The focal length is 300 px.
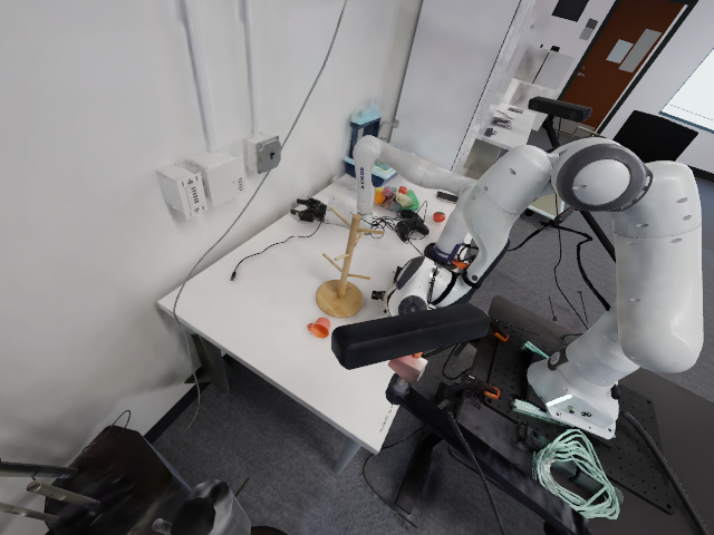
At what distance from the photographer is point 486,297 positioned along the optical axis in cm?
223.3

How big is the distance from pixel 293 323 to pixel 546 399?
72.1 cm

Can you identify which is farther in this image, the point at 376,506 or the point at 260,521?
the point at 376,506

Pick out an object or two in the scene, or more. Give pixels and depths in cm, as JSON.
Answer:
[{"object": "black game controller", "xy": [405, 225], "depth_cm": 131.3}]

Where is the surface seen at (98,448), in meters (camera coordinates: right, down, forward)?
(-0.756, 0.531, 0.868)

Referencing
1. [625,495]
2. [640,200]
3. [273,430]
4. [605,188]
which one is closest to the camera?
[605,188]

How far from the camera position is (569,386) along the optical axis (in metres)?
0.716

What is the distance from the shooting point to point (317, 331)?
91.4 cm

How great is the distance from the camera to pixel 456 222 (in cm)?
110.5

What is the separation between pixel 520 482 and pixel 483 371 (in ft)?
1.998

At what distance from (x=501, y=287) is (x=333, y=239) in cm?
167.9

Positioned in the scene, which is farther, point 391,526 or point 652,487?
point 391,526

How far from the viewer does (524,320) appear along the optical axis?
1028mm

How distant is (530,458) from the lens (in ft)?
2.352

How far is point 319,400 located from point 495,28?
1.735m

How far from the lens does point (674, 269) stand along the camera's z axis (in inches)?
19.45

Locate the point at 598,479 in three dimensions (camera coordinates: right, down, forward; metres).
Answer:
(0.540, 0.476, 0.664)

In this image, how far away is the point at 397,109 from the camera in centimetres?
176.6
